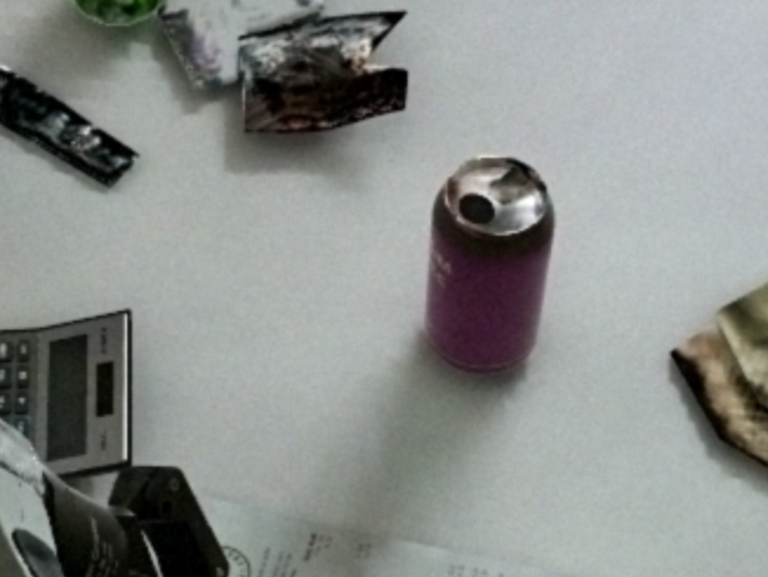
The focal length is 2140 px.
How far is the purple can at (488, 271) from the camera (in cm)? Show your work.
Actual size ≈ 12.7 cm
Opposite edges: (480, 374), (498, 155)
Size in the image = √((498 − 480)² + (374 − 155)²) = 220 px
Distance from the camera = focal length × actual size ÷ size in the image = 2140 × 12.7 ÷ 220 = 123.5 cm
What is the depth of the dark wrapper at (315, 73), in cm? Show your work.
Actual size ≈ 9.6 cm
Opposite edges: (242, 78), (397, 68)
Size in the image = √((397 − 242)² + (78 − 68)²) = 155 px
Distance from the camera = focal length × actual size ÷ size in the image = 2140 × 9.6 ÷ 155 = 132.5 cm
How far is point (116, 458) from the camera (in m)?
1.14
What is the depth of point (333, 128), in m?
1.29
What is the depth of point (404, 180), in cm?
128.7
